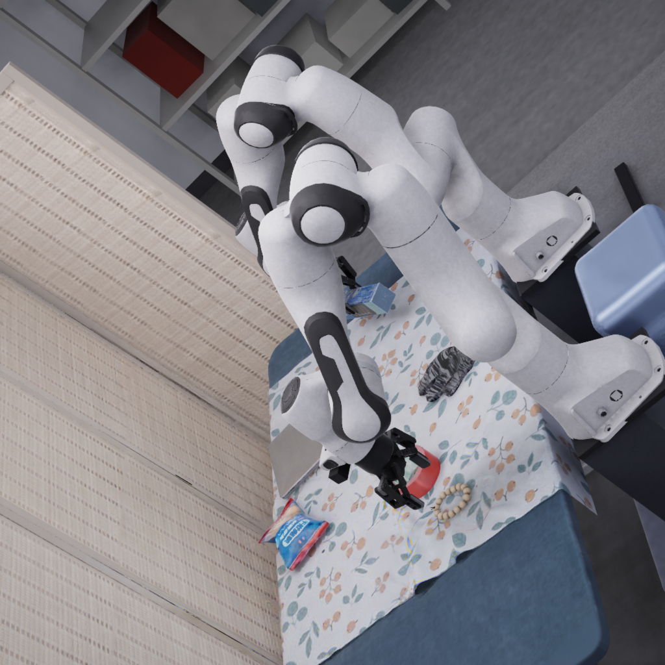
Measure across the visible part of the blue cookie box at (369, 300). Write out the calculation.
Actual span ≈ 6.9 cm
Opposite edges: (367, 285), (372, 315)
Apparent span = √((372 − 367)² + (315 − 285)²) = 30 px
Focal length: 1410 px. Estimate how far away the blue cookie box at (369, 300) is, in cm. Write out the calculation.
Distance = focal length × actual span / apparent span = 1410 × 6.9 / 30 = 324.3 cm
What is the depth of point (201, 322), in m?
3.62
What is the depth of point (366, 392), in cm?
234.2
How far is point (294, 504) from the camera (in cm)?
307.8
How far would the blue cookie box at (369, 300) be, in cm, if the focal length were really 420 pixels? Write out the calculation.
Distance = focal length × actual span / apparent span = 420 × 6.9 / 30 = 96.6 cm
